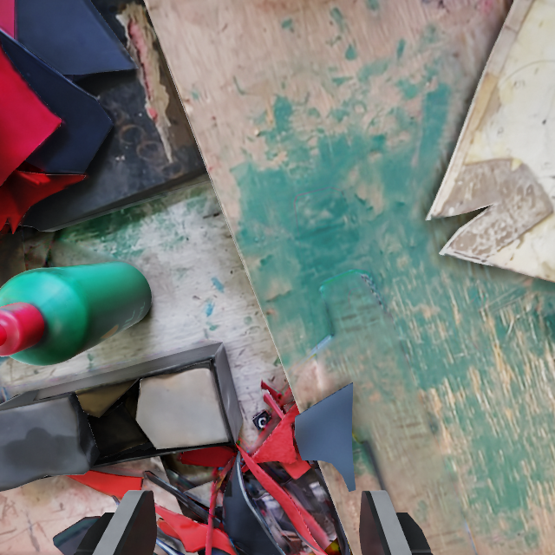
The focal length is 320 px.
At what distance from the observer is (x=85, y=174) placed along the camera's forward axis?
234 mm

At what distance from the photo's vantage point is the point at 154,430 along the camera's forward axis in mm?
238

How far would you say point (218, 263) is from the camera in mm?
252

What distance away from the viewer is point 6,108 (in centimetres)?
20.3

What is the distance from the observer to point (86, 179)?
9.21 inches

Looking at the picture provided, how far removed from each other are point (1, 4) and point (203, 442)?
32.0 centimetres

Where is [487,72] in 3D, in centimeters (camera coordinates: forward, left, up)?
(18.0, -11.7, 11.4)

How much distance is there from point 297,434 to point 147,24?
0.957ft

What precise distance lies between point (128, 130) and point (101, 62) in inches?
1.73

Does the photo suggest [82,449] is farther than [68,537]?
Yes

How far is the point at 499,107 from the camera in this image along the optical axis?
0.183m

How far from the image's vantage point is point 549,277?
0.197 metres

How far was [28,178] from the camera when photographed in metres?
0.213

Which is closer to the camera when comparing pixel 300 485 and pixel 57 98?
pixel 57 98

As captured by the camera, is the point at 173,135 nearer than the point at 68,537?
No

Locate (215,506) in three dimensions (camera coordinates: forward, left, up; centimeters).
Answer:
(26.0, 5.0, -18.4)

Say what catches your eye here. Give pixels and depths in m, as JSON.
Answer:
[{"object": "blue-grey offcut", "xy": [334, 428], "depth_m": 0.208}, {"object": "green glue bottle", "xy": [88, 312], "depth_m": 0.180}]

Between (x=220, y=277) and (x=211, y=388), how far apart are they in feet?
0.268
